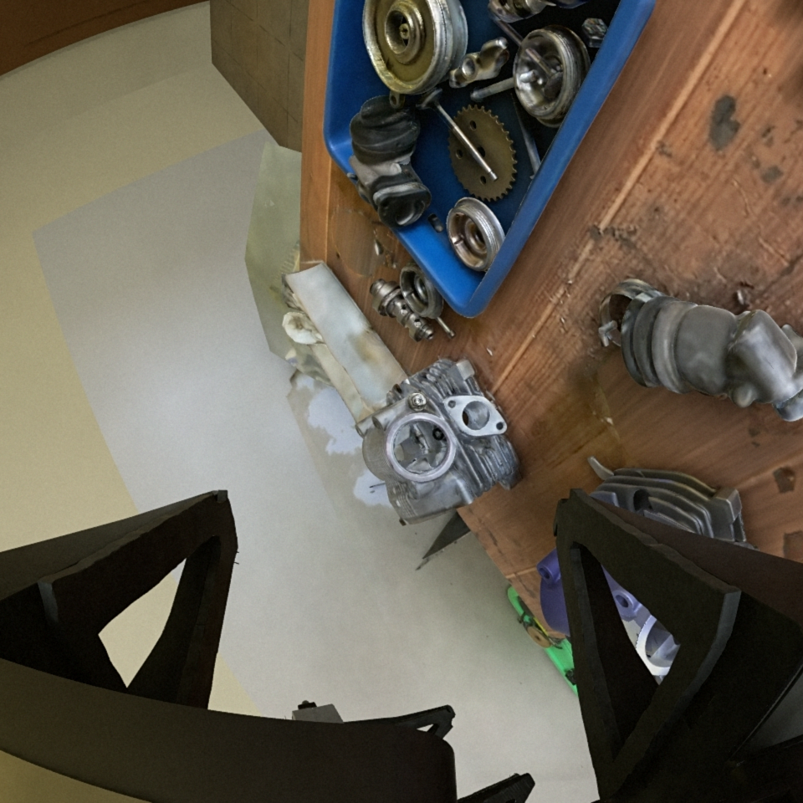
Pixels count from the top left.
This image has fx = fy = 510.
Prompt: how far sideways is the toothed gear located at (499, 153) from the tool tip
Round it. Write numbers in words.
Response: right two inches

Prompt: how far sideways is the intake elbow located at (758, 345) from the tool tip
Round it. Write numbers in words.
Response: right five inches

Prompt: how far sideways is pixel (716, 384) from the tool tip
Round it. Write numbers in words.
Response: right five inches

Prompt: how far sideways is pixel (437, 375) from the tool tip
Round it. Write numbers in words.
Response: right one inch

Prompt: Tell me whether the engine valve located at (431, 102) is left or right of the end effector.
Response: right

Prompt: lateral/vertical alignment correction for the intake manifold located at (381, 125)
Round it. Write numbers in words.
Response: left one inch, up four inches

Prompt: In this picture, how far from the camera is the intake elbow located at (758, 345)? Round it. Write numbers in words.
Response: six inches

Prompt: How far ahead along the tool axis is pixel (716, 384) from the TCP? Round it. Write numbers in words.
Response: three inches

